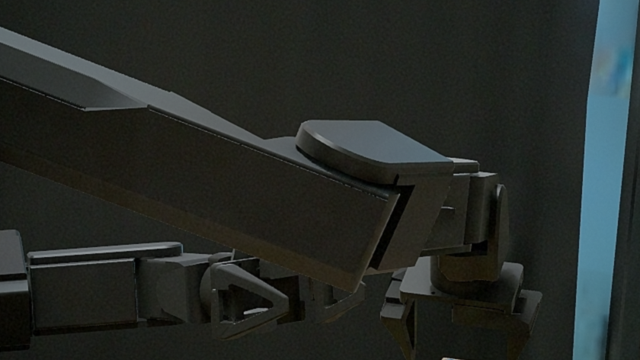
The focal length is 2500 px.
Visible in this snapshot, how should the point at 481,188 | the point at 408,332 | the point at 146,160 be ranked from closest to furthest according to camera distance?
the point at 146,160, the point at 481,188, the point at 408,332

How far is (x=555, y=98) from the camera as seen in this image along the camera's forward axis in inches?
140.35

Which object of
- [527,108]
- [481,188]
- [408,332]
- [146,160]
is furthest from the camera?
[527,108]

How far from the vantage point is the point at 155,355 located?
12.553 ft

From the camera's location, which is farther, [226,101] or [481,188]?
[226,101]

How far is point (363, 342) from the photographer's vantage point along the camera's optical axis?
146.65 inches

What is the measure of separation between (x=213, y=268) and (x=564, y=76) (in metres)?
1.366

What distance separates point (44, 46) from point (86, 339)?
2021 millimetres

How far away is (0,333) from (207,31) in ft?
4.569

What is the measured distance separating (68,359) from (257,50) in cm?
58.2

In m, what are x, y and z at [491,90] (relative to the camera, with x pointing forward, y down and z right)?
(3.585, -0.128, 0.246)

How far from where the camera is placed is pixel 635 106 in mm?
3561

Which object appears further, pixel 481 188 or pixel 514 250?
pixel 514 250

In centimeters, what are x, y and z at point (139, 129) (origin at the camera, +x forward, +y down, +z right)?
(182.6, -3.7, -13.2)

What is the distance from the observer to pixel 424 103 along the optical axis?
362.1 cm

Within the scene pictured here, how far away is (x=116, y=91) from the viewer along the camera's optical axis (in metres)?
1.828

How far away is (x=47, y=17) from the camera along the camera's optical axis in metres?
3.759

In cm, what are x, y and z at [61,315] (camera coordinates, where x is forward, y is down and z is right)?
(238.1, 12.9, -24.7)

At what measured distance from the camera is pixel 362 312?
3.717 m

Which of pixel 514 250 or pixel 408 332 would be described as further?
pixel 514 250

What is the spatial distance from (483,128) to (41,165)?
1.818 metres

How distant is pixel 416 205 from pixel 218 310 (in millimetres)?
357

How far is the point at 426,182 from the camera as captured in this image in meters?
1.949
